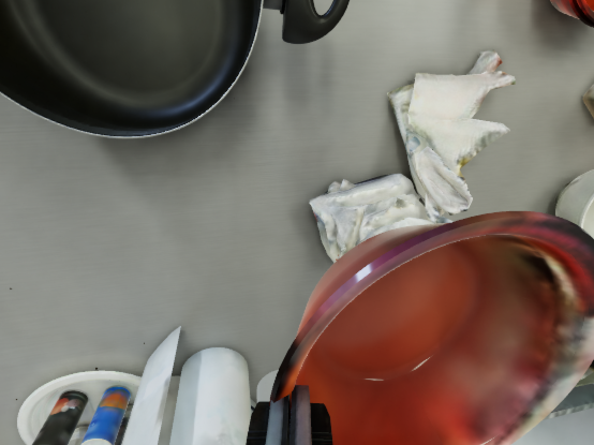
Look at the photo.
Query: For the TCP to reach the crumpled white cloth at (422, 118), what translation is needed in the TCP frame?
a: left by 16 cm; down by 11 cm; forward by 33 cm
b: right by 16 cm; up by 11 cm; forward by 33 cm
c: left by 16 cm; up by 11 cm; forward by 33 cm
d: right by 16 cm; down by 11 cm; forward by 33 cm
Result: b: right by 16 cm; up by 11 cm; forward by 33 cm
